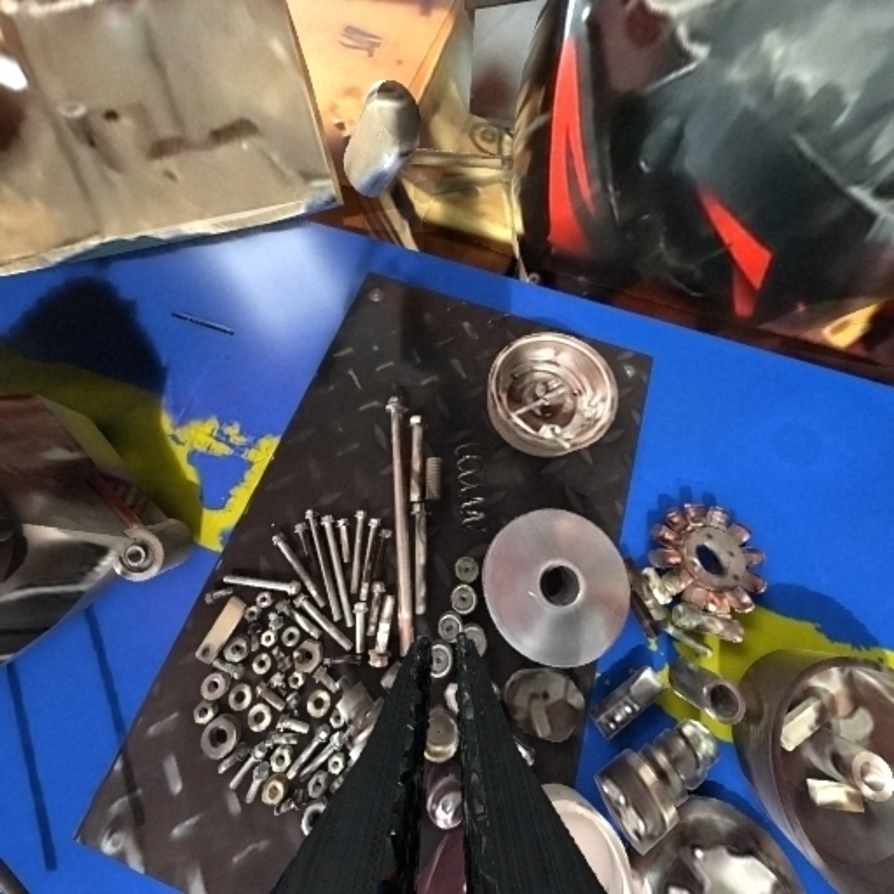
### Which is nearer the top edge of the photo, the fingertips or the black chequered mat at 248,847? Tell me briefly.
The fingertips are nearer the top of the photo than the black chequered mat at 248,847.

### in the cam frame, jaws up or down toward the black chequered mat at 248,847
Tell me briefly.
Direction: down.

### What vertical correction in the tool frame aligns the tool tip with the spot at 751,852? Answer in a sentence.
The gripper should go 23.2 centimetres down.

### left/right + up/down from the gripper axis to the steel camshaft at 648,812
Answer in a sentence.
Correction is 12.4 centimetres right and 18.9 centimetres down.

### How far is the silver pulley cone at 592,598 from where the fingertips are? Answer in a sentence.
That's about 17.6 centimetres.

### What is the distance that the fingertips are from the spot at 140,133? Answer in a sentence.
Distance is 32.6 centimetres.

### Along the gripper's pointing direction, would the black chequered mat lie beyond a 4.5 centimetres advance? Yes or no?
No

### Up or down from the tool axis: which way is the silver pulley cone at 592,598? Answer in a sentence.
The gripper should go down.

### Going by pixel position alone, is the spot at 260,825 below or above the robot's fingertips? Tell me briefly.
The spot at 260,825 appears below the robot's fingertips in the camera image.

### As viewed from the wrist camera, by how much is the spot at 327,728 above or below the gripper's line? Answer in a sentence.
You need 18.3 centimetres down.

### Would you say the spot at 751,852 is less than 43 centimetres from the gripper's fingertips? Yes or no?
Yes

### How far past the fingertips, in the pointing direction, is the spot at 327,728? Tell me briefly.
7.1 centimetres in the pointing direction.

